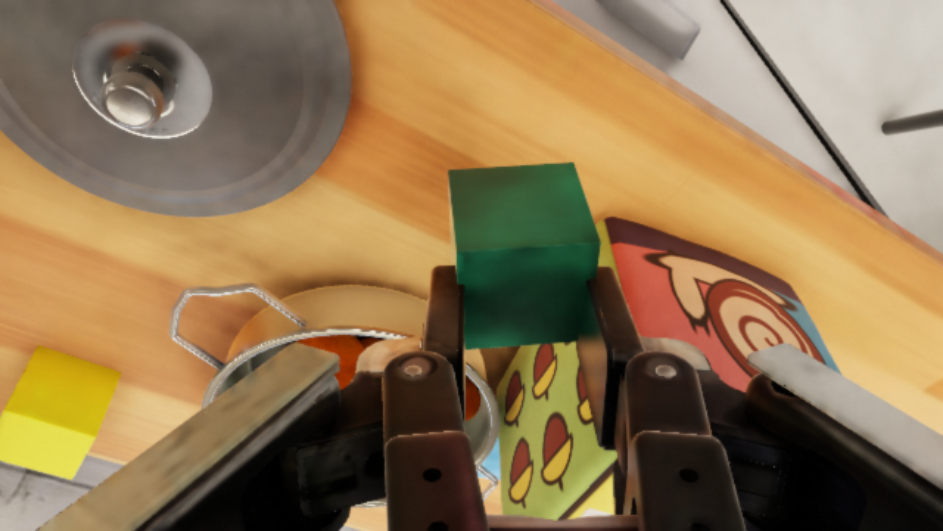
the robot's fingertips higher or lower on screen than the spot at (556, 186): lower
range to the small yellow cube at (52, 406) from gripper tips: 18 cm
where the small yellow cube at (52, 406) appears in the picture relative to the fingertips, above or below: below
